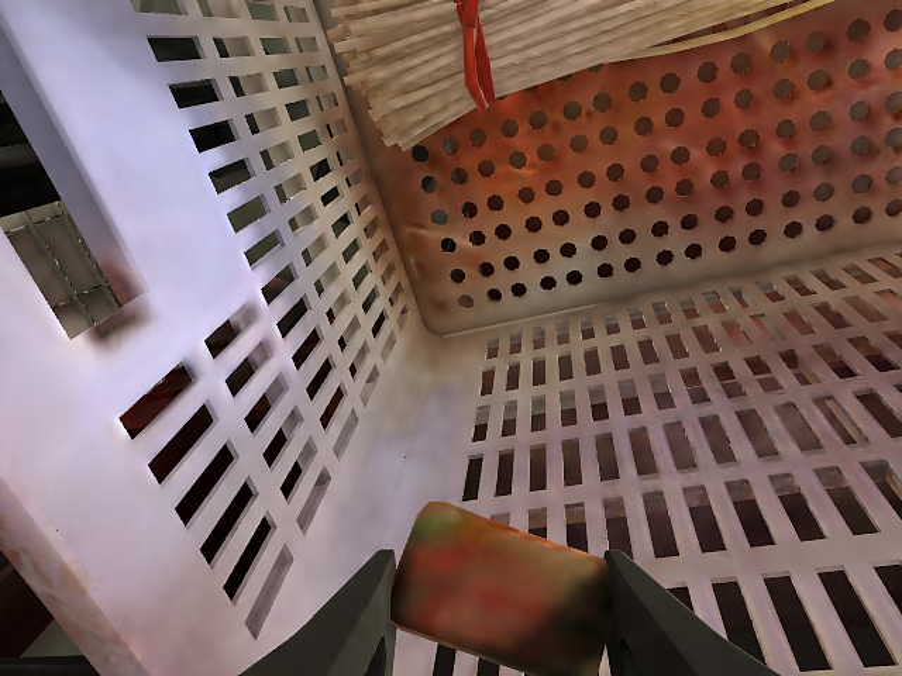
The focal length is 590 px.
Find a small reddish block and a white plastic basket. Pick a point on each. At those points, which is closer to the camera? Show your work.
Small reddish block: at (470, 592), depth ≈ 10.2 cm
White plastic basket: at (161, 258), depth ≈ 19.0 cm
Depths: 10.2 < 19.0
Closer: small reddish block
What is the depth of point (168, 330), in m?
0.187
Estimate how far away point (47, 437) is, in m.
0.140
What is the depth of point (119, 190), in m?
0.179
